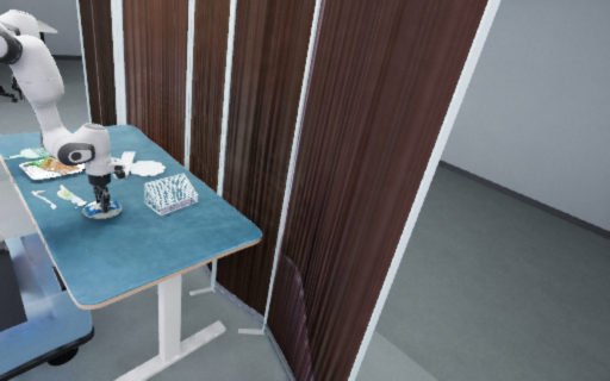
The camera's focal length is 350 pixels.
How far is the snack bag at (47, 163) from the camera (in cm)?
151.7
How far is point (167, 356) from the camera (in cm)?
163.7
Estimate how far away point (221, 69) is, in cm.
159.8
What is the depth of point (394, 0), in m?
0.945
